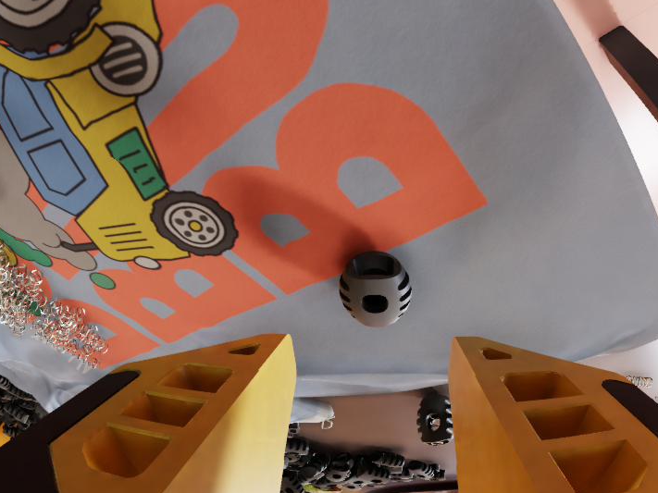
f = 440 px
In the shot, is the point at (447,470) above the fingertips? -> no
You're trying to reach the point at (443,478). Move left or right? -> right
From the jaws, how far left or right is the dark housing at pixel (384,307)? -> right 0.3 centimetres
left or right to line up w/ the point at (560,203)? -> right
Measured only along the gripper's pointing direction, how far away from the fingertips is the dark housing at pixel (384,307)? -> about 1.0 centimetres
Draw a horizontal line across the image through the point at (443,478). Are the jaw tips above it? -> yes
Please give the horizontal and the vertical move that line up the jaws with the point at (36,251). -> left 10.1 centimetres, up 1.3 centimetres
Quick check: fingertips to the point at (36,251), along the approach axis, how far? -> about 1.6 centimetres
